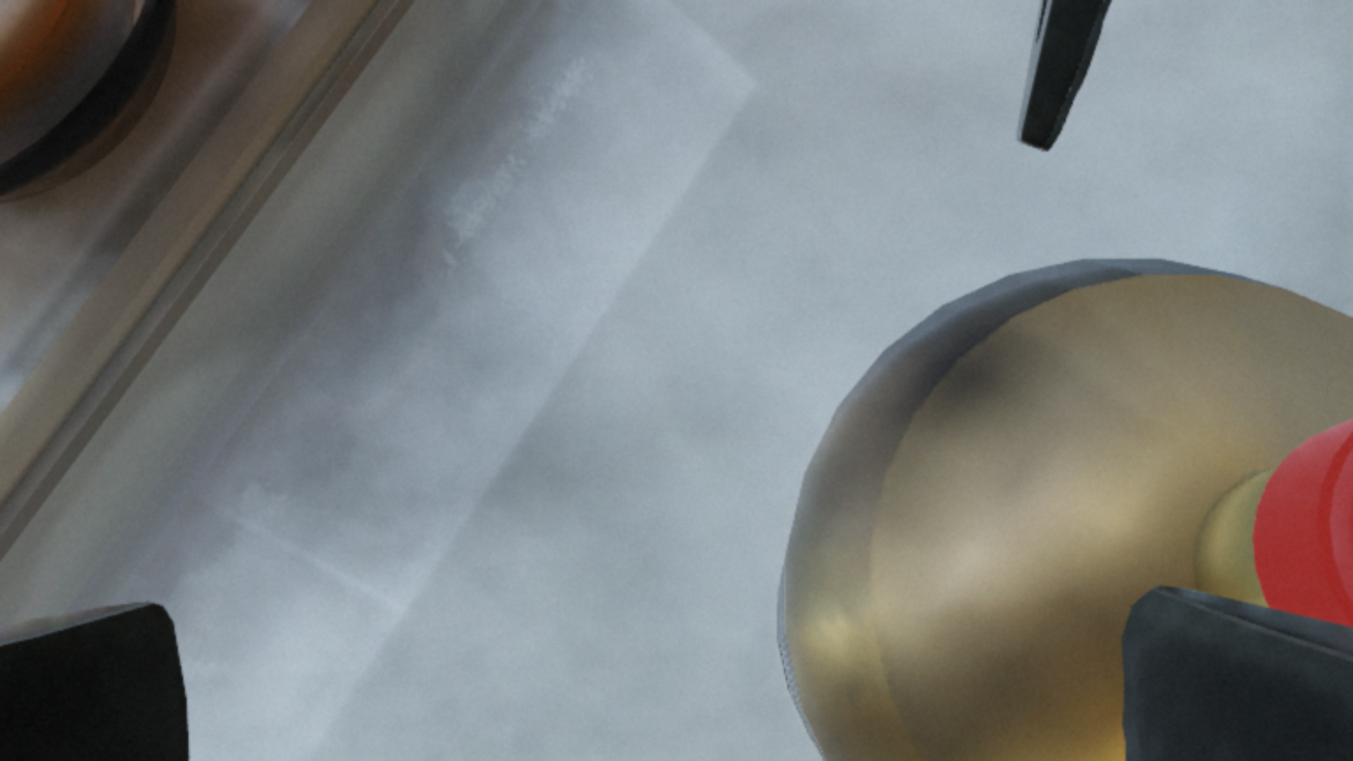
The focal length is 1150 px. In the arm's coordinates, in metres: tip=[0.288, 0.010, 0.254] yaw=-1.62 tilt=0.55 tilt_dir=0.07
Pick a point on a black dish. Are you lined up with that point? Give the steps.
Black dish: at (69, 159)
Where the gripper would land: (739, 661)
Error right in the picture ≈ -0.173 m
Error up in the picture ≈ 0.129 m
Picture right, in the arm's axes = (cos(yaw), sin(yaw)) = (cos(-1.62), sin(-1.62)) = (-0.049, -0.999)
Picture up, in the arm's axes = (-sin(yaw), cos(yaw)) = (0.999, -0.049)
Move = error right × picture right + error up × picture up = -0.173 × (-0.049, -0.999) + 0.129 × (0.999, -0.049) = (0.137, 0.167) m
New position = tip + move = (0.288, 0.010) + (0.137, 0.167) = (0.425, 0.177) m
Distance to move = √(0.137² + 0.167²) = 0.216 m
Lined up (within 0.02 m)? 0.216 ≥ 0.02, so no
